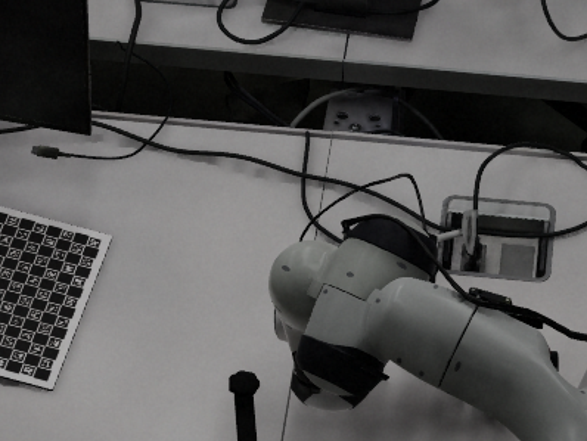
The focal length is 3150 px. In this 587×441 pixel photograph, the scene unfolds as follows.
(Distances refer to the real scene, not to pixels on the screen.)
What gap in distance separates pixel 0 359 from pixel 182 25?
74.0 centimetres

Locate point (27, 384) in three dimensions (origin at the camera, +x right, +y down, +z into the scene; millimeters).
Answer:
(-359, 221, 4239)

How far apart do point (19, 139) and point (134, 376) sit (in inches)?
19.77

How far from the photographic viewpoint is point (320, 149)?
4580mm

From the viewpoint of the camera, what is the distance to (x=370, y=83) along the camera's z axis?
472.1 centimetres

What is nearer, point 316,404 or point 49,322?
point 316,404

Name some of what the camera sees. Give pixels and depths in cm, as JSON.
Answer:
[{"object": "checkered calibration board", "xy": [9, 316], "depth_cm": 431.6}]

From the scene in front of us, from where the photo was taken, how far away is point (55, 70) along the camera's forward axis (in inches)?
171.08

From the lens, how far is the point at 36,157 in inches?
179.67

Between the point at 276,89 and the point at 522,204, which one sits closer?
the point at 522,204

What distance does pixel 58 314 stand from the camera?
4329 mm

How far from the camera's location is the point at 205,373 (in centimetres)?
426.4

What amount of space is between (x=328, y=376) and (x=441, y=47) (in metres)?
1.221

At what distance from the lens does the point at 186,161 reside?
4.560 metres

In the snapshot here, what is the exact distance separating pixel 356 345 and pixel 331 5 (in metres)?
1.265

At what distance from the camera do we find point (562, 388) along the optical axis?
137.32 inches

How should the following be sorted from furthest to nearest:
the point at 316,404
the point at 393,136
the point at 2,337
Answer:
1. the point at 393,136
2. the point at 2,337
3. the point at 316,404

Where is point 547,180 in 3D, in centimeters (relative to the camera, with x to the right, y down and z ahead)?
(36.7, -5.7, 453.9)
